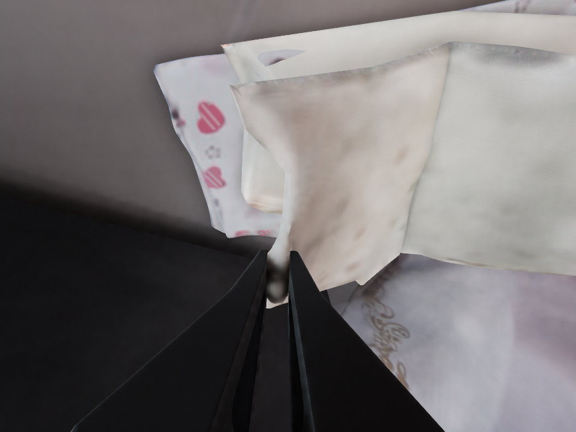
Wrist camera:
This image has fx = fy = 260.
Is the camera more than 3 in away from the spot at pixel [573, 24]? Yes or no?
Yes.
Say the depth of the spot at pixel [481, 39].
6.5 in.
How much distance lies between the spot at pixel [537, 263] and the spot at pixel [481, 39], point to point?
6.4 in.
What distance is the spot at pixel [554, 246] from the camera at?
7.1 in.
Which one is more distant from the lens: the spot at pixel [95, 212] or the spot at pixel [537, 263]?
The spot at pixel [95, 212].
